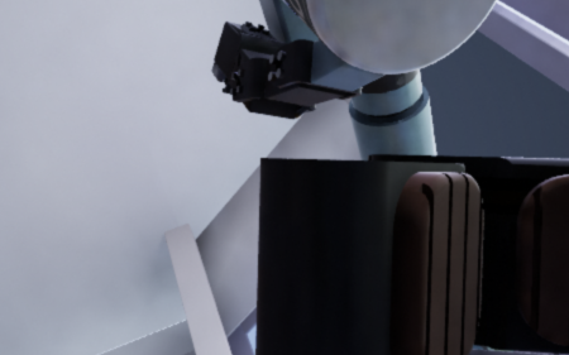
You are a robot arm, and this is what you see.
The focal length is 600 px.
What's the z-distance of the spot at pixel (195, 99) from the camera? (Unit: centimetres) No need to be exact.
203 cm.
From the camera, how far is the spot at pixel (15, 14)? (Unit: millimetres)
Close to 1697 mm.
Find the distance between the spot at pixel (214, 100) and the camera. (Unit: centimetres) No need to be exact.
Somewhere near 206 cm.
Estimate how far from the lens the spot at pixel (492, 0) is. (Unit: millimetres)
Its depth is about 178 mm.
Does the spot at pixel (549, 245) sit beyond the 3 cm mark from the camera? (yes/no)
Yes.
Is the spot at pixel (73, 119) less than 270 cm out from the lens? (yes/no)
Yes.
